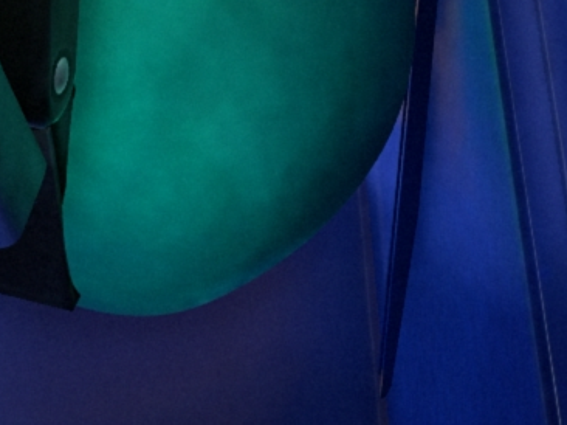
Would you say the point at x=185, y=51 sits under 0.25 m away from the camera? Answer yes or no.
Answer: No.
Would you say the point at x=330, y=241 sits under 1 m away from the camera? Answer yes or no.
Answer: Yes.
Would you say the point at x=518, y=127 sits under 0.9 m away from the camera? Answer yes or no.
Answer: Yes.
